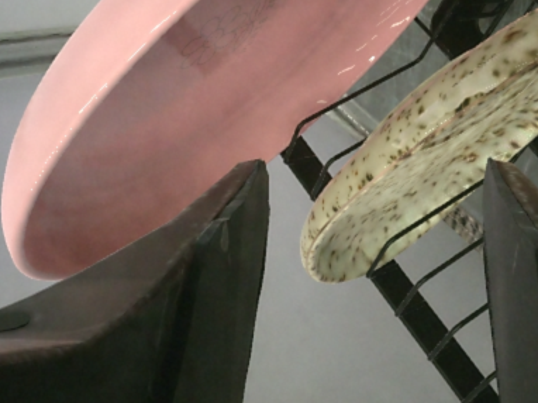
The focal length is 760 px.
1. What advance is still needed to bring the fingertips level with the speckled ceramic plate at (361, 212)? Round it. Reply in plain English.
Roughly 0.08 metres.
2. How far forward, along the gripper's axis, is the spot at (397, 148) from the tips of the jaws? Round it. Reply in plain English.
0.05 metres or so.
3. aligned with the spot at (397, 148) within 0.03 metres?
No
